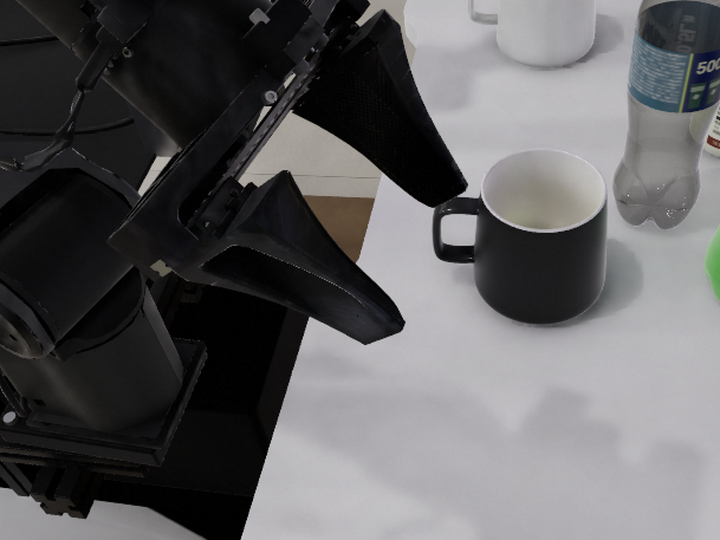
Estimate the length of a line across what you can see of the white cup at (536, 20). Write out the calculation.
Physical span ≈ 11.6 cm
Opposite edges: (472, 20), (595, 20)
Span in pixels = 595 − 472 = 123 px
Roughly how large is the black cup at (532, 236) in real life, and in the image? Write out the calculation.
Physical span ≈ 11.7 cm
Opposite edges: (431, 236), (607, 236)
Span in pixels = 607 − 431 = 176 px
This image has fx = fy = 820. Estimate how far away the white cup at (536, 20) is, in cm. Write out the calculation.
Depth = focal length × physical span ÷ span in pixels = 820 × 11.6 ÷ 123 = 77.3 cm
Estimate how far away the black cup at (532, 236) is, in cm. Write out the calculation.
Depth = focal length × physical span ÷ span in pixels = 820 × 11.7 ÷ 176 = 54.5 cm
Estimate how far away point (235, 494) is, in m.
1.072
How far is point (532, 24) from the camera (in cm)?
74.7
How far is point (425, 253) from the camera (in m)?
0.629
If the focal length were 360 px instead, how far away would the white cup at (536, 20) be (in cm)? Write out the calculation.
Depth = focal length × physical span ÷ span in pixels = 360 × 11.6 ÷ 123 = 34.0 cm
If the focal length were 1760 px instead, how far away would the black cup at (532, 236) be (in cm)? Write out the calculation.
Depth = focal length × physical span ÷ span in pixels = 1760 × 11.7 ÷ 176 = 117.0 cm
